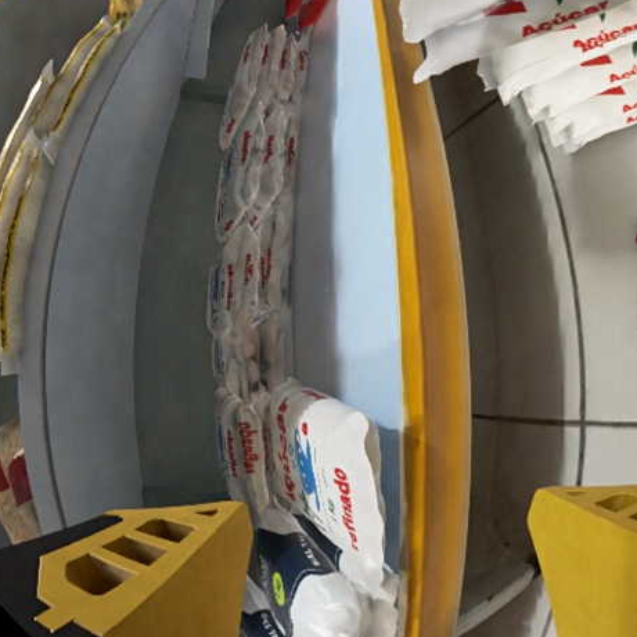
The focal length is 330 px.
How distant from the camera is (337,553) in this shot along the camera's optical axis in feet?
0.782

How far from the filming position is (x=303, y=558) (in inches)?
9.01

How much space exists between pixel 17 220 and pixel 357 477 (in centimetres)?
30.2

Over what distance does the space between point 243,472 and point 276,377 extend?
0.432 ft

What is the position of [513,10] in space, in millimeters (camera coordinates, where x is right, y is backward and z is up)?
(105, -100, 175)

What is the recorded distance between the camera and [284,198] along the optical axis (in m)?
0.462

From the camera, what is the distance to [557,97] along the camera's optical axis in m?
0.168

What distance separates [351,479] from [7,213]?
313mm

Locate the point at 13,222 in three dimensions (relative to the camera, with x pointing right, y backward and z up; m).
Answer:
(-0.236, -0.165, 0.064)

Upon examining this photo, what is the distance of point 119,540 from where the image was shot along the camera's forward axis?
45mm

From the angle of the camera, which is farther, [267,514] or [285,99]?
[285,99]

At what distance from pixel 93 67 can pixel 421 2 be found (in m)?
0.295

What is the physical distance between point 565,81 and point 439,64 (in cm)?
11.2

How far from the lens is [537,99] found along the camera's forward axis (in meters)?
0.186

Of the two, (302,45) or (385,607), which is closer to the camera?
(385,607)

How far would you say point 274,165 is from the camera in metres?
0.432

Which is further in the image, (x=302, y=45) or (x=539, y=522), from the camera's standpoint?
(x=302, y=45)

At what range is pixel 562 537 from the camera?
5.2cm

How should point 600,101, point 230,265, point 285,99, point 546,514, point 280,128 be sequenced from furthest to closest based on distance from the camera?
1. point 285,99
2. point 280,128
3. point 230,265
4. point 600,101
5. point 546,514

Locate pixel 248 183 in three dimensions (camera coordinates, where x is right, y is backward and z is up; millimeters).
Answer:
(-99, -413, 181)

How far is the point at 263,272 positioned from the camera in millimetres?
435

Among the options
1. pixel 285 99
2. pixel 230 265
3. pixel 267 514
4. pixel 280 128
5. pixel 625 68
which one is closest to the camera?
pixel 625 68

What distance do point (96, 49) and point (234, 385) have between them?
16.36 inches
